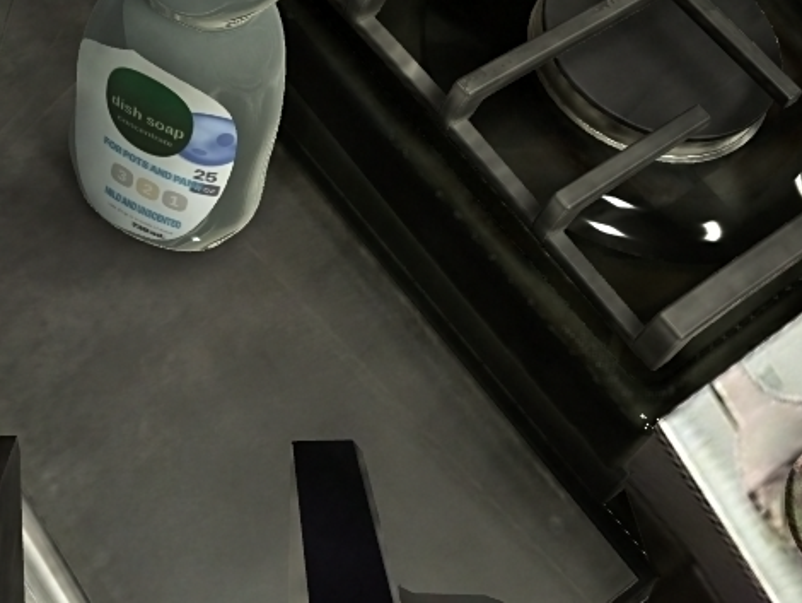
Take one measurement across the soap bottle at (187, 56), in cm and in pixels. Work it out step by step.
Real size ≈ 7.8 cm
Opposite edges: (83, 32), (284, 80)
Size in the image = √((284 - 83)² + (80 - 32)²) = 207 px
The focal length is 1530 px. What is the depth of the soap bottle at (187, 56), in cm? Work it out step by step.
Depth = focal length × real size / size in the image = 1530 × 7.8 / 207 = 57.7 cm
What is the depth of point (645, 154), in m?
0.593
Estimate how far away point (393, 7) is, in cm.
68.9
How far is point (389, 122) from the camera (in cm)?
61.6
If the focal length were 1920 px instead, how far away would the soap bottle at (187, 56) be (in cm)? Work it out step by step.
Depth = focal length × real size / size in the image = 1920 × 7.8 / 207 = 72.3 cm
